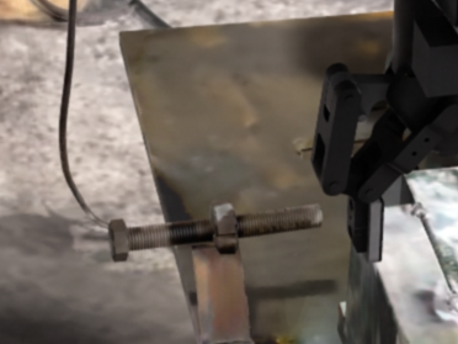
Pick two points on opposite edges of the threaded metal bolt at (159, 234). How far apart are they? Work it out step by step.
Actual span ≈ 6.6 cm
Endpoints: (109, 241), (214, 228)
Apparent span = √((214 - 109)² + (241 - 228)²) = 106 px
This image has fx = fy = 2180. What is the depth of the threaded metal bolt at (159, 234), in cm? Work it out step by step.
Distance from the camera = focal length · actual span / apparent span = 2180 · 6.6 / 106 = 135.7 cm
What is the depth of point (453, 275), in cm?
124.8
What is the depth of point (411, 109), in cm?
102.7
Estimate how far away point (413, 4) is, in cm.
99.2
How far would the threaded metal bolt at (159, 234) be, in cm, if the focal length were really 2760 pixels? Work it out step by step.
Distance from the camera = focal length · actual span / apparent span = 2760 · 6.6 / 106 = 171.8 cm
